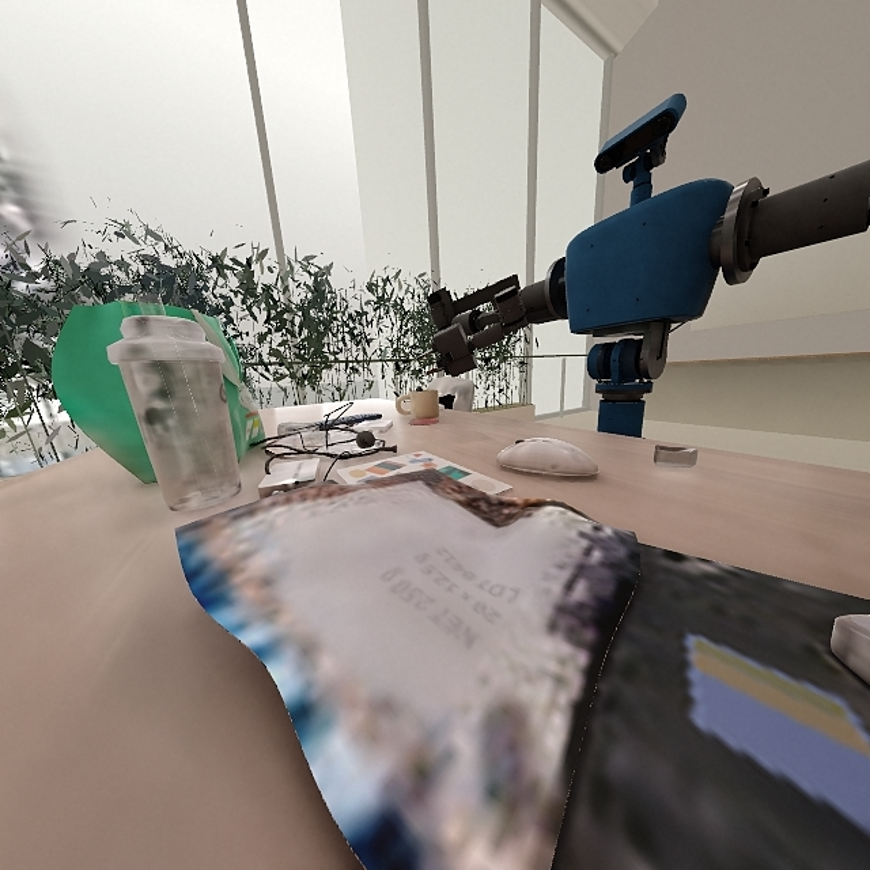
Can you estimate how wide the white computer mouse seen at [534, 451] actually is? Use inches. 1.8 inches
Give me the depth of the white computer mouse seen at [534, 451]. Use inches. 14.2 inches
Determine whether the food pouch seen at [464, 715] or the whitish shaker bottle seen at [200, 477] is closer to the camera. the food pouch
